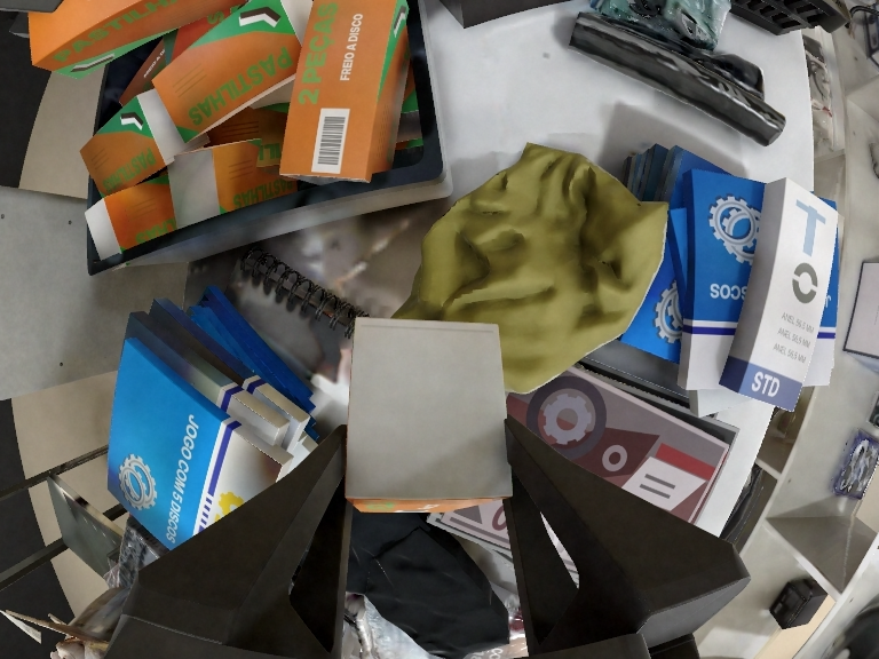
Would you say the orange white box at (419,415) is wider than 10 centimeters? Answer yes or no. Answer: no
the depth at the flat parts box at (726,205)? Roughly is fine. Answer: 17 centimeters
Is it the orange white box at (419,415) or the black crate at (221,231) that's farther from the camera? Answer: the black crate
